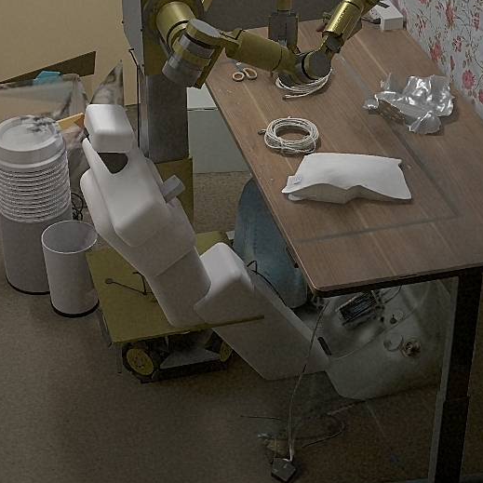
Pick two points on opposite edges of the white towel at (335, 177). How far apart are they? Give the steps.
Actual size ≈ 31.5 cm
Opposite edges: (292, 175), (405, 181)
Size in the image = √((405 - 292)² + (181 - 175)²) = 113 px
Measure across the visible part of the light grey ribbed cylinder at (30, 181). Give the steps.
Actual size ≈ 66.7 cm
Opposite edges: (25, 115), (40, 294)
Size in the image = √((40 - 25)² + (294 - 115)²) = 180 px
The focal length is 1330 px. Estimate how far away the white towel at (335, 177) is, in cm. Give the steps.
Depth = focal length × actual size / size in the image = 1330 × 31.5 / 113 = 370.8 cm
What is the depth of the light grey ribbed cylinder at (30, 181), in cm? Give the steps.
Depth = focal length × actual size / size in the image = 1330 × 66.7 / 180 = 492.8 cm
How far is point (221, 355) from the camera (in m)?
4.414
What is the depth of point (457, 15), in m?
4.093
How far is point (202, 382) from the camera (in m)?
4.443
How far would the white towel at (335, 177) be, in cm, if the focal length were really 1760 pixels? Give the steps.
Depth = focal length × actual size / size in the image = 1760 × 31.5 / 113 = 490.6 cm
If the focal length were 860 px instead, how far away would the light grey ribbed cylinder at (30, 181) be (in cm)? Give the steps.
Depth = focal length × actual size / size in the image = 860 × 66.7 / 180 = 318.7 cm
